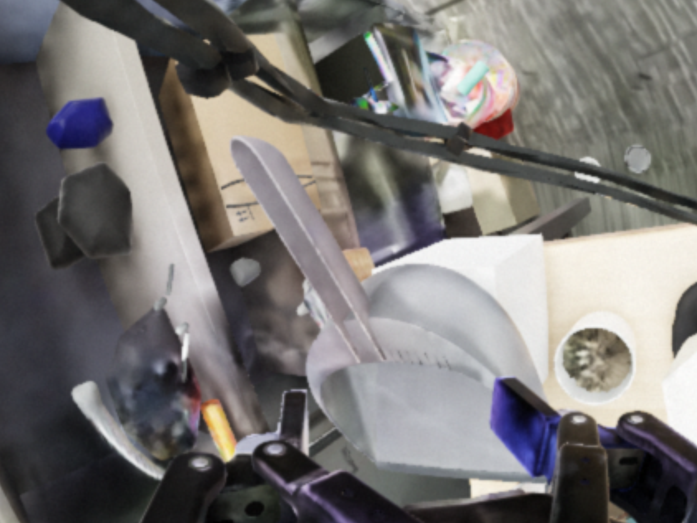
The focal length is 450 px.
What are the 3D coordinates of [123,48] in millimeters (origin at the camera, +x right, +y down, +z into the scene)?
(-329, -332, 568)

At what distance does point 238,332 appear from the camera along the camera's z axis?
1168 millimetres

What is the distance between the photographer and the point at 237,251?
115.7 cm

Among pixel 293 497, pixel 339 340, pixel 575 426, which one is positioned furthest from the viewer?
pixel 339 340

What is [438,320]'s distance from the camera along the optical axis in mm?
281

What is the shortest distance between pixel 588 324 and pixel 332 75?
88.9 cm

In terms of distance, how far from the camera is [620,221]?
122.7 cm

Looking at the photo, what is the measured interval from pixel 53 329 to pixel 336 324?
0.796 meters

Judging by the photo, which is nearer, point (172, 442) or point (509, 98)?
point (172, 442)

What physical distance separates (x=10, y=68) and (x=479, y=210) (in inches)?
50.13

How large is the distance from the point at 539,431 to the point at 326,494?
0.254 ft

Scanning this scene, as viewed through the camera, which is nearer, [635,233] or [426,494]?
[635,233]

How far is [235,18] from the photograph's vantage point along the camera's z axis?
95.6 cm

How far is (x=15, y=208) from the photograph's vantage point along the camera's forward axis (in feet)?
2.501

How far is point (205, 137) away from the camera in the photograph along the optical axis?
2.412 feet

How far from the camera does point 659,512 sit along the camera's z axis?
8.8 centimetres

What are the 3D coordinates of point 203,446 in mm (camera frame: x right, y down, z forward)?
(-297, 386, 845)
